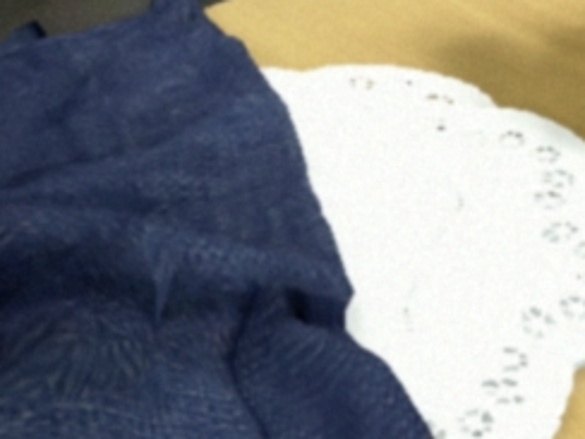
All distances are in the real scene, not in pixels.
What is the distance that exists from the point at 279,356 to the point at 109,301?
2.52 inches

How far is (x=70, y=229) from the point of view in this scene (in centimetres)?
26.7

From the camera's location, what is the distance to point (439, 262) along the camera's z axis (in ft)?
1.29

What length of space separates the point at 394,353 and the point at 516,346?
4.2 centimetres

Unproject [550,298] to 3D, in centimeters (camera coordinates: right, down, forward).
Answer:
(9.2, 2.8, 37.0)

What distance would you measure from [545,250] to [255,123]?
0.14 m

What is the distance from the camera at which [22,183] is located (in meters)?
0.41

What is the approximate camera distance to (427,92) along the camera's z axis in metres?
0.49

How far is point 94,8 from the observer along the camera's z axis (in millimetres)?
2183

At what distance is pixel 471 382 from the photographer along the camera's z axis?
344mm

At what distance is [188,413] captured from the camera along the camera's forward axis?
26.8 centimetres

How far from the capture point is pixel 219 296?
1.009 feet

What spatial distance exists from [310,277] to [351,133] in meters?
0.14

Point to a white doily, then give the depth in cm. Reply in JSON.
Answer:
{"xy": [466, 320], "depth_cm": 36.7}

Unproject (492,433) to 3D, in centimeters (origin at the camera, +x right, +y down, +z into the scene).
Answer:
(6.2, 6.7, 32.4)
